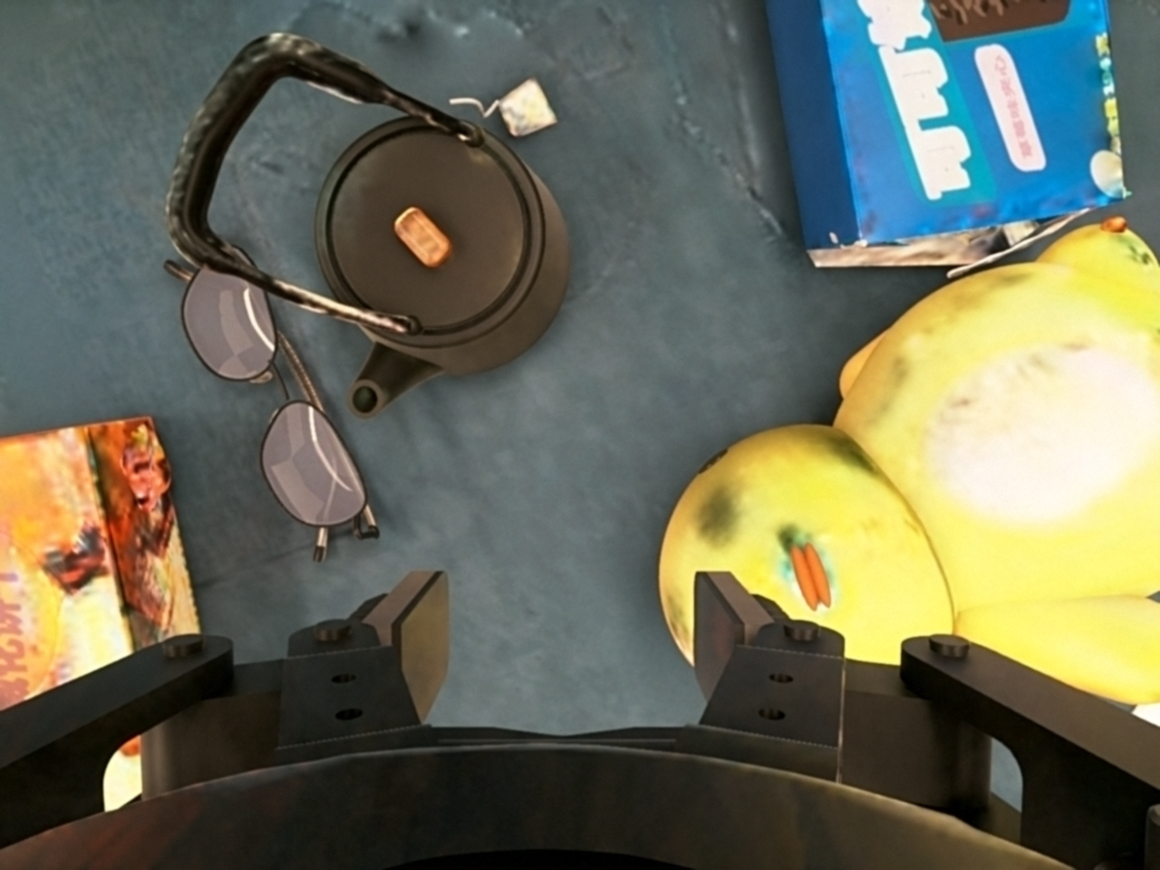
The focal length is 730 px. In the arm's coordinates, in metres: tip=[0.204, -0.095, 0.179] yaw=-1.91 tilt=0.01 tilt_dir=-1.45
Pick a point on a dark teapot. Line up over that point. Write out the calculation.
Dark teapot: pixel (421, 351)
Going straight down, the gripper lands at: (572, 500)
Offset right in the picture: about -0.053 m
Offset up in the picture: about 0.061 m
Picture right, in the arm's axes = (cos(yaw), sin(yaw)) = (cos(-1.91), sin(-1.91)) = (-0.333, -0.943)
Picture up, in the arm's axes = (-sin(yaw), cos(yaw)) = (0.943, -0.333)
Move = offset right * picture right + offset up * picture up = -0.053 * (-0.333, -0.943) + 0.061 * (0.943, -0.333) = (0.075, 0.030) m
Target = tip + move = (0.204, -0.095) + (0.075, 0.030) = (0.279, -0.065) m
Length of the move = sqrt(0.075^2 + 0.030^2) = 0.081 m
Lined up to begin with (within 0.02 m)? 0.081 >= 0.02, so no
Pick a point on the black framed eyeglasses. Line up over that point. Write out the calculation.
Black framed eyeglasses: pixel (233, 343)
Going straight down, the gripper lands at: (572, 500)
Offset right in the picture: about -0.135 m
Offset up in the picture: about 0.065 m
Picture right, in the arm's axes = (cos(yaw), sin(yaw)) = (cos(-1.91), sin(-1.91)) = (-0.333, -0.943)
Picture up, in the arm's axes = (-sin(yaw), cos(yaw)) = (0.943, -0.333)
Move = offset right * picture right + offset up * picture up = -0.135 * (-0.333, -0.943) + 0.065 * (0.943, -0.333) = (0.106, 0.106) m
Target = tip + move = (0.204, -0.095) + (0.106, 0.106) = (0.310, 0.011) m
Length of the move = sqrt(0.106^2 + 0.106^2) = 0.150 m
Lined up to begin with (within 0.02 m)? 0.150 >= 0.02, so no
